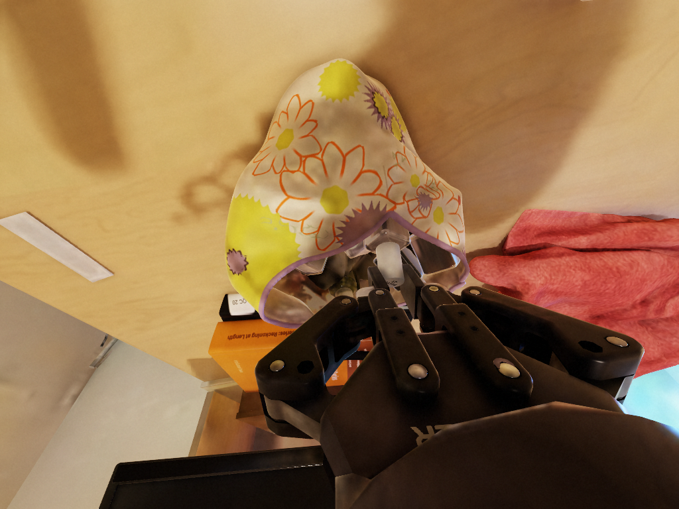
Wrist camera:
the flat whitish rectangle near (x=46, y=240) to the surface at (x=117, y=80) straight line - 200 mm
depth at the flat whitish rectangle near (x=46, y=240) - 247 mm
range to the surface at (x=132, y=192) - 220 mm
